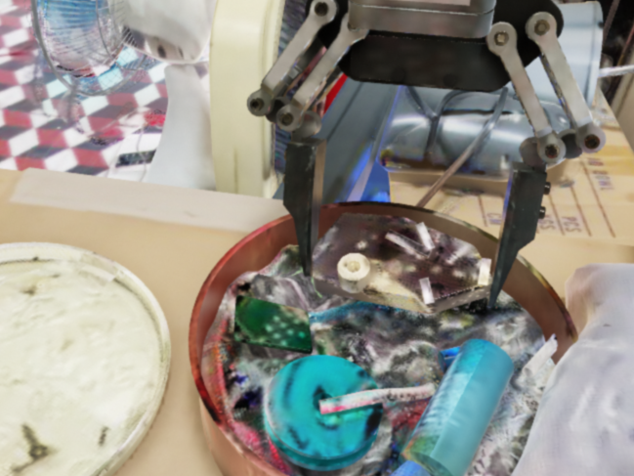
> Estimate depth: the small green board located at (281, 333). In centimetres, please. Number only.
27.1
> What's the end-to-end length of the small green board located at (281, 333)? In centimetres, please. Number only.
3.1
